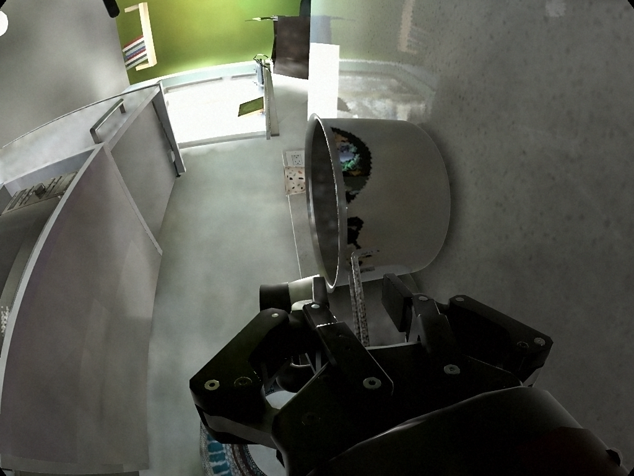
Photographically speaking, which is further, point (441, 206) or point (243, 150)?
point (243, 150)

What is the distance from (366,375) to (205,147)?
120.8 centimetres

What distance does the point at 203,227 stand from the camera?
0.773 m

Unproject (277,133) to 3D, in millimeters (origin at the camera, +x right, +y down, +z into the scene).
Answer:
(-174, -462, 1125)

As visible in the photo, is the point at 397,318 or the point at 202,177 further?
the point at 202,177

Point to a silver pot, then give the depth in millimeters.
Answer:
(372,191), 184 millimeters

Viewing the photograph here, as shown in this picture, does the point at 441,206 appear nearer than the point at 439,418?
No

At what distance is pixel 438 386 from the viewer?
0.066 metres

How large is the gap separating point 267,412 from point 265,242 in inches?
27.23

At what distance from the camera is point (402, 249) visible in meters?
0.205

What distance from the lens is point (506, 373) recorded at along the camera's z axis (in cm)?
6.8

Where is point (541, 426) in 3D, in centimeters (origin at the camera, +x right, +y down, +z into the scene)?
(3.7, 3.1, 2.5)

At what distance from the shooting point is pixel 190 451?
38.7cm

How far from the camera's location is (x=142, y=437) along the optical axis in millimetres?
366

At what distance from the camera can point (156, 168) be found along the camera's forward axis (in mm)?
750

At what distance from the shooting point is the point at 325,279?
28.1cm

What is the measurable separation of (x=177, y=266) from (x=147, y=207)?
20.1 cm

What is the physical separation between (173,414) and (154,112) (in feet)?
2.866

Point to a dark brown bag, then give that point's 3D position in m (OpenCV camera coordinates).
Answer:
[296,36], at (-0.075, -0.731, 0.787)
